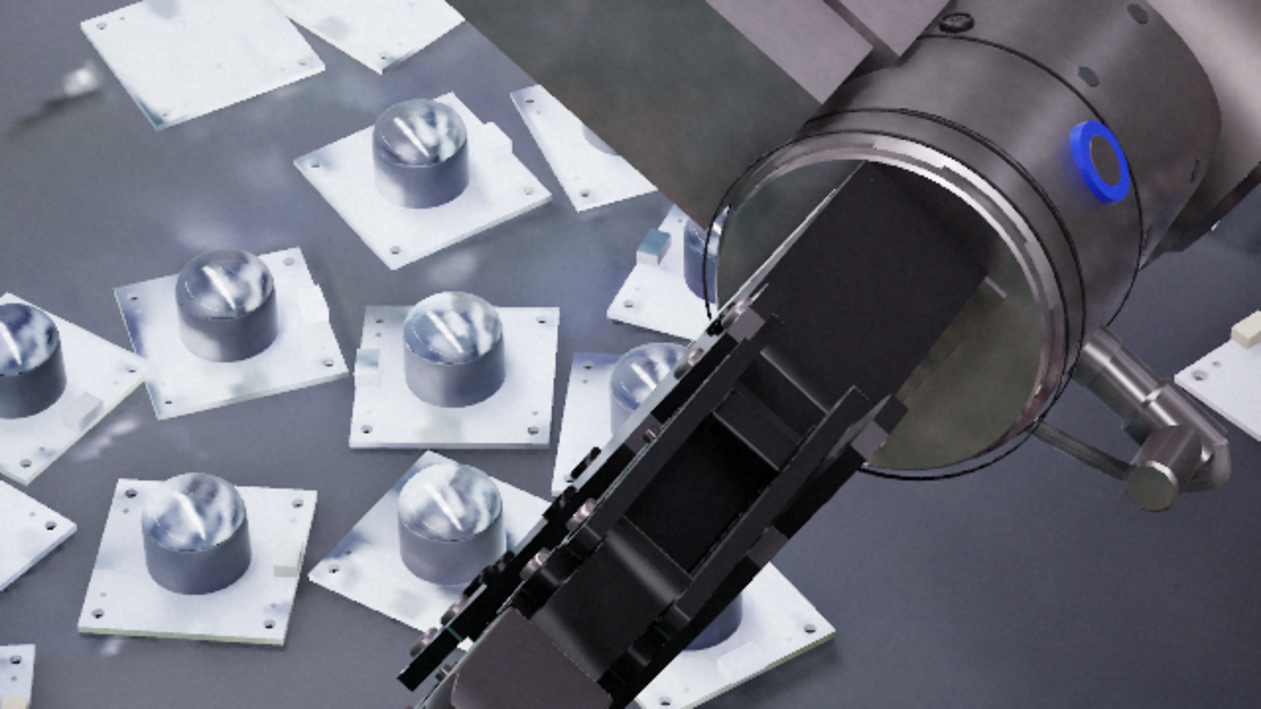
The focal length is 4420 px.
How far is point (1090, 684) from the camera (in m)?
0.857
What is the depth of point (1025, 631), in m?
0.868
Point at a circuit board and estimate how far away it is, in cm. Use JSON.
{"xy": [219, 536], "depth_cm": 86.9}
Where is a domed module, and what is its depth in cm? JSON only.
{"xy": [460, 381], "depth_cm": 91.0}
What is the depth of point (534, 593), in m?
0.564
